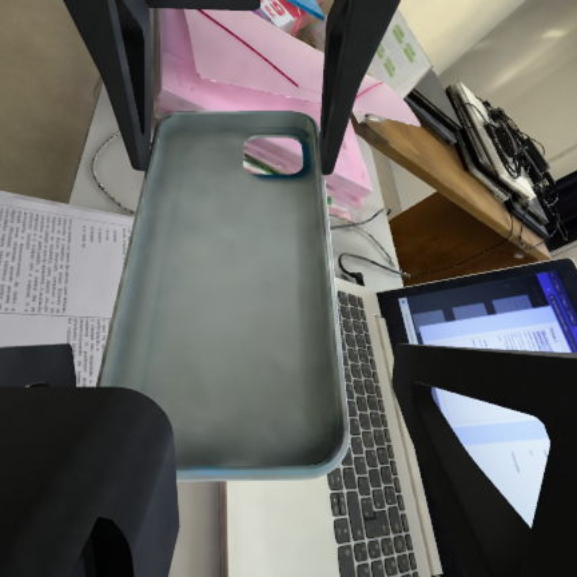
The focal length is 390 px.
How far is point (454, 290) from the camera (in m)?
0.53
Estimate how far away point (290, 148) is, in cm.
49.3
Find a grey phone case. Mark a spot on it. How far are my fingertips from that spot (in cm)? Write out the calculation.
Where the fingertips would meet: at (233, 364), depth: about 12.1 cm
Grey phone case: at (271, 339), depth: about 13.8 cm
Ahead = object depth - fingertip depth = 13.8 - 12.1 = 1.7 cm
Right of the fingertips: about 1.2 cm
Down from the fingertips: about -0.5 cm
Distance = sqrt(ahead^2 + right^2 + down^2) = sqrt(1.7^2 + 1.2^2 + (-0.5)^2) = 2.1 cm
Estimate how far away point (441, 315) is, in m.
0.53
